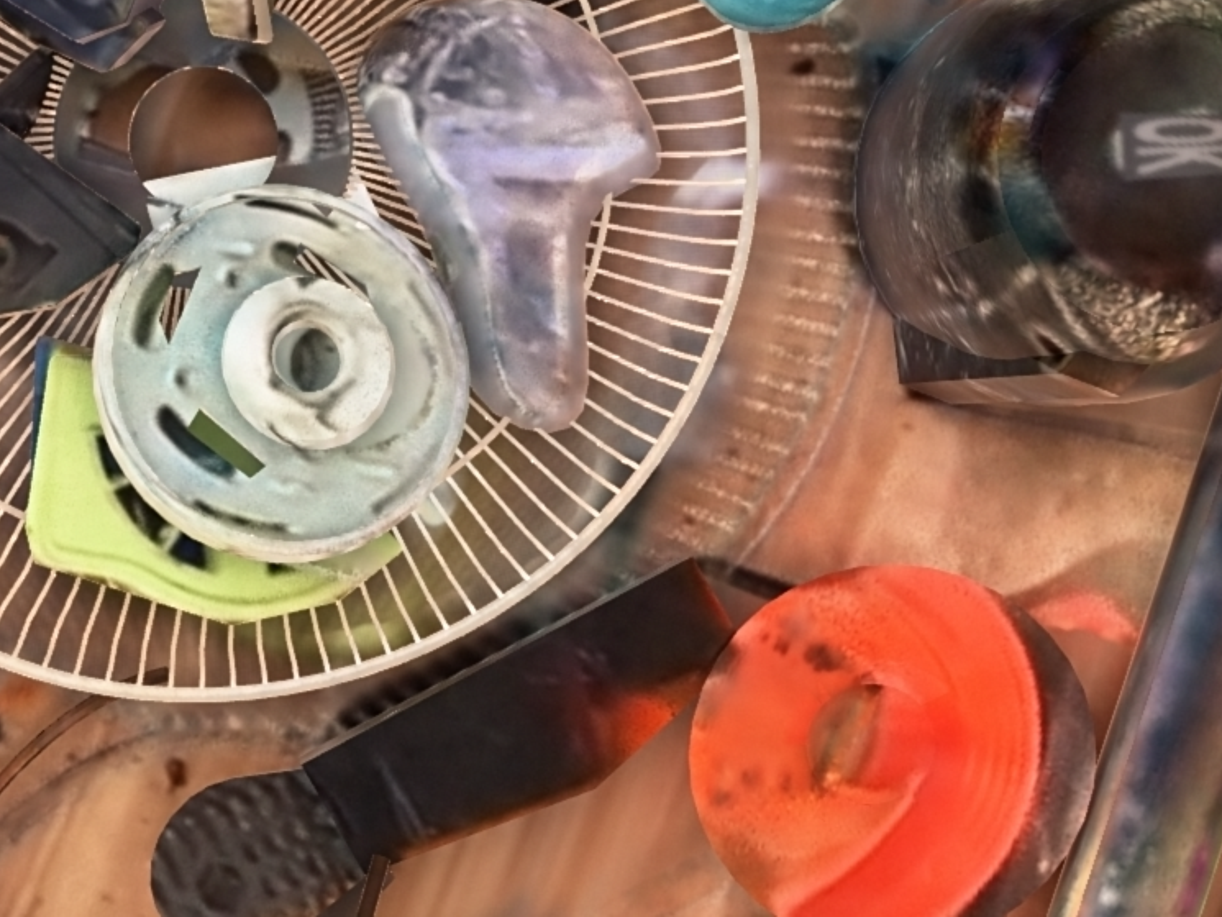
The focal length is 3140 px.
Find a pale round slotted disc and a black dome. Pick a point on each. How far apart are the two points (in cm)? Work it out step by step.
Pale round slotted disc: at (374, 450), depth ≈ 94.8 cm
Black dome: at (1066, 218), depth ≈ 86.8 cm
Gap in the image plane ≈ 20.7 cm
Depth gap = 94.8 - 86.8 = 8.0 cm
Straight-line distance = √(gap in the image plane² + depth gap²) = √(20.7² + 8.0²) = 22.2 cm
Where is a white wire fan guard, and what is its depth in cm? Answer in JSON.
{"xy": [304, 64], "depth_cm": 97.1}
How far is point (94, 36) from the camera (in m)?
0.947
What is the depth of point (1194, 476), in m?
0.975
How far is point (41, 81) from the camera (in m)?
0.970
